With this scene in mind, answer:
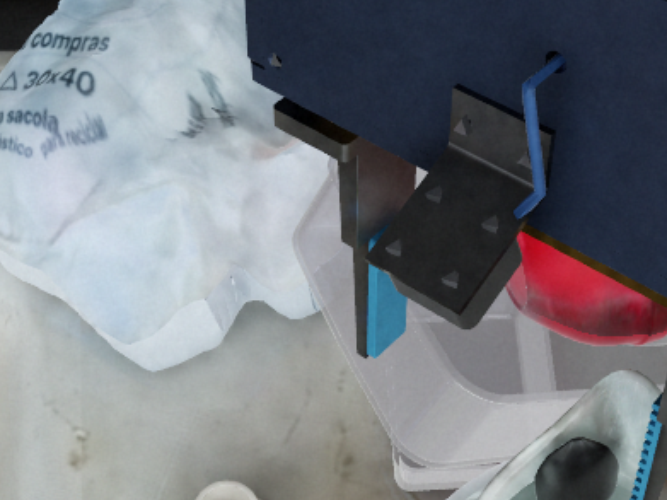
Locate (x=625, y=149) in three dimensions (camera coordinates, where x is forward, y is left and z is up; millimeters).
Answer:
(301, -62, 22)

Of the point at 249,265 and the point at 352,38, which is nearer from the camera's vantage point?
the point at 352,38

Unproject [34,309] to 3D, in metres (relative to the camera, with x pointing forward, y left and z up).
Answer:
(0.705, 0.146, -0.029)

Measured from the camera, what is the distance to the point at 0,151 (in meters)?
0.66

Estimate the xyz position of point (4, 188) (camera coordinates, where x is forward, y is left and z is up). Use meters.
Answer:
(0.664, 0.151, 0.028)

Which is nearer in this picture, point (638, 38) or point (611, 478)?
point (638, 38)

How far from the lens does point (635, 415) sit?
524mm

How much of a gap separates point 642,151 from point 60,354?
1.467 feet

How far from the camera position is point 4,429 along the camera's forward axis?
0.70 metres

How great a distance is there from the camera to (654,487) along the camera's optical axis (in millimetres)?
378

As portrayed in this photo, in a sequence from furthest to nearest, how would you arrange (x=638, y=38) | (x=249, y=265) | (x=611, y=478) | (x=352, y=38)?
1. (x=249, y=265)
2. (x=611, y=478)
3. (x=352, y=38)
4. (x=638, y=38)

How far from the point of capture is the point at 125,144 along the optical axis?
66.2cm

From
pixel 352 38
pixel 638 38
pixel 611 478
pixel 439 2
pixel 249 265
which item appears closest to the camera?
pixel 638 38

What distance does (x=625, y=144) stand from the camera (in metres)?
0.30

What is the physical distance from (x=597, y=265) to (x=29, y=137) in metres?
0.38

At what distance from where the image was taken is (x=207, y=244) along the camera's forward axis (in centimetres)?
64.3

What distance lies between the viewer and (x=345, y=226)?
0.40 metres

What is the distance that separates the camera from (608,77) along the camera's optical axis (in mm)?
294

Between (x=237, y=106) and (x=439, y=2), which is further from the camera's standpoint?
(x=237, y=106)

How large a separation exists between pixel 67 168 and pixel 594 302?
9.69 inches

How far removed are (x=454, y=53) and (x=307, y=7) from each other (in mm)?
44

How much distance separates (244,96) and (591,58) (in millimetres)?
405

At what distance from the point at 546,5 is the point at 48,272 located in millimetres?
407
